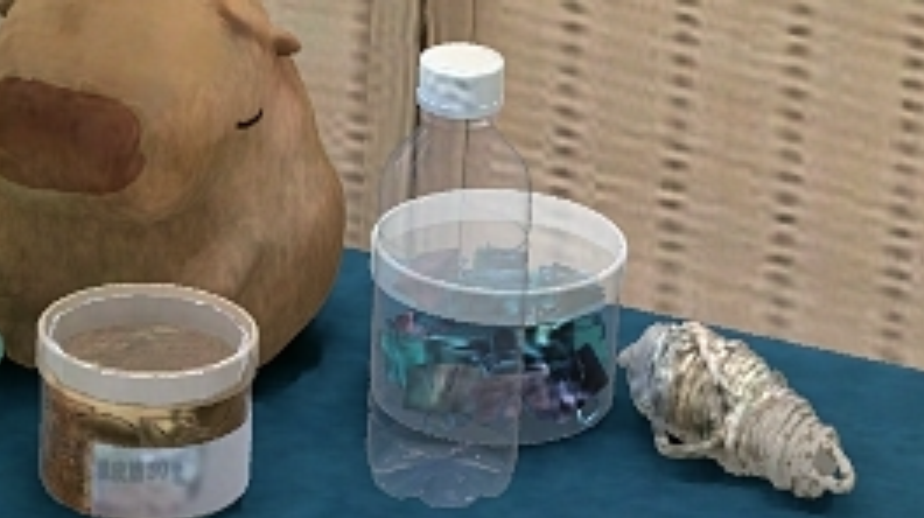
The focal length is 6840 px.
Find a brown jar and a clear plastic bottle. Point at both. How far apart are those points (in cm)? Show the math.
Brown jar: pixel (145, 456), depth: about 257.5 cm
Clear plastic bottle: pixel (446, 334), depth: about 258.1 cm
Gap across the image: about 12.2 cm
Depth gap = 258.1 - 257.5 = 0.6 cm
Distance = sqrt(gap across the image^2 + depth gap^2) = sqrt(12.2^2 + 0.6^2) = 12.2 cm
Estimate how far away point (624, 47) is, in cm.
328.7
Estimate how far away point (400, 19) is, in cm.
334.0
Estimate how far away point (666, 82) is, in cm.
328.2
